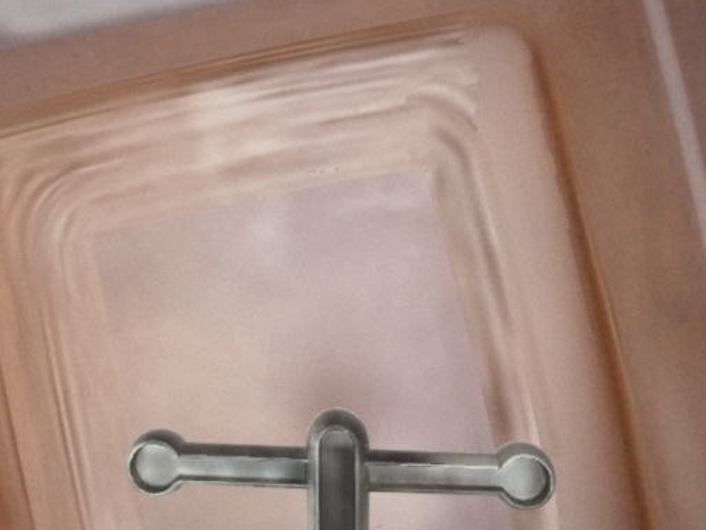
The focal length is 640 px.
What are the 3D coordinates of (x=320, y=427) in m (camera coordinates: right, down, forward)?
(-0.008, 0.043, 0.169)

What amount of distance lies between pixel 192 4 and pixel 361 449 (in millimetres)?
127

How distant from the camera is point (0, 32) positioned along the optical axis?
16.9cm

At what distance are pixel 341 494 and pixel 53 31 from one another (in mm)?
146

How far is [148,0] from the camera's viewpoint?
0.167 meters

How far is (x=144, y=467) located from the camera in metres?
0.176

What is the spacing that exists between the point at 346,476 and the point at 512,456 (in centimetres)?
4.5

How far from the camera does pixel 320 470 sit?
17.4 centimetres

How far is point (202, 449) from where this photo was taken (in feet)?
0.570

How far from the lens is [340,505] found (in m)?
0.175

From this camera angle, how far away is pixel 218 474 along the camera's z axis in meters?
0.176

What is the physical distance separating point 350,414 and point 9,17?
133 millimetres

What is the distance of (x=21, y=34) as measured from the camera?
171 millimetres

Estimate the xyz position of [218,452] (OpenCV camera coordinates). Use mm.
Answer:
(-36, 50, 173)

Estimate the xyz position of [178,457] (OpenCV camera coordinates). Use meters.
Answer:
(-0.046, 0.051, 0.172)

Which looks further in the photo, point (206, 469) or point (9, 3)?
point (206, 469)

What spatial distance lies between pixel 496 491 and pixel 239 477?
0.069 metres

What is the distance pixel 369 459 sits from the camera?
0.171 m
